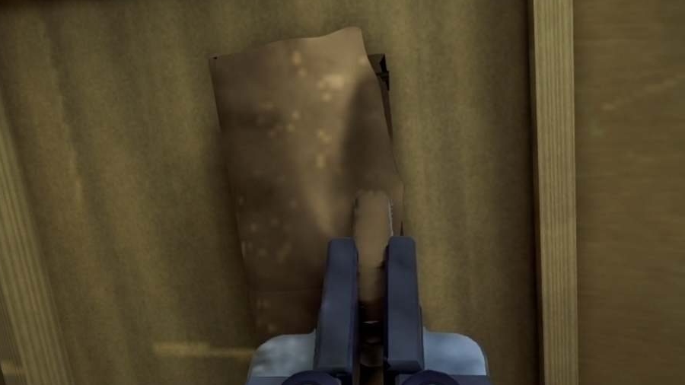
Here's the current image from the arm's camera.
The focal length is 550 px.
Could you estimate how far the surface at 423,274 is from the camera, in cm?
about 15.6cm
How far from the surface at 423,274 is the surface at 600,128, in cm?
about 6.2cm
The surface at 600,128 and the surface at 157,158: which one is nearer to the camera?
the surface at 600,128
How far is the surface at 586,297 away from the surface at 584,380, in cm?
about 2.6cm
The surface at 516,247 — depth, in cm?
about 14.7cm
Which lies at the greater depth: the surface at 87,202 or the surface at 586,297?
the surface at 87,202
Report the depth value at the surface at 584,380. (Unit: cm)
about 16.0cm
